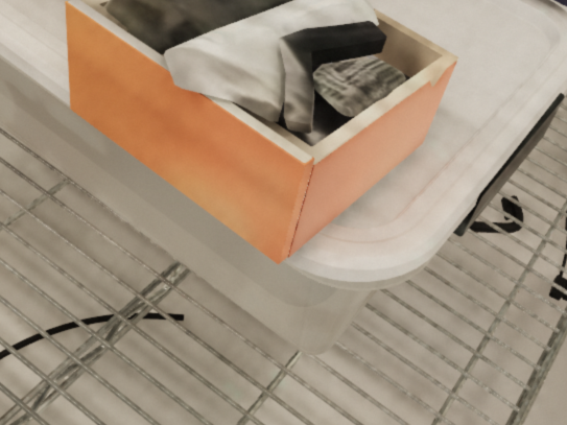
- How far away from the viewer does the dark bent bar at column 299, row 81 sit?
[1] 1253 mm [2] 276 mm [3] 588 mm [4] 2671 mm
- 2
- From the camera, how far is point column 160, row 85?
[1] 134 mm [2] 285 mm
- 2
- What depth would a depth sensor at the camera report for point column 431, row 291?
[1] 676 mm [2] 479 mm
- 1
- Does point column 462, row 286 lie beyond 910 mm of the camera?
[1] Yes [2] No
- 2
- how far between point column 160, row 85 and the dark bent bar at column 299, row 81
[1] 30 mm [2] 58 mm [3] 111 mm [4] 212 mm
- 2
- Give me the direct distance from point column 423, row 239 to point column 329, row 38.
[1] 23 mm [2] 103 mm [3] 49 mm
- 2
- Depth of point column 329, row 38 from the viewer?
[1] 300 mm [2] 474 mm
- 1
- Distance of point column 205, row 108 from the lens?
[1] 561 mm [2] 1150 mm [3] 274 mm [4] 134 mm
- 3
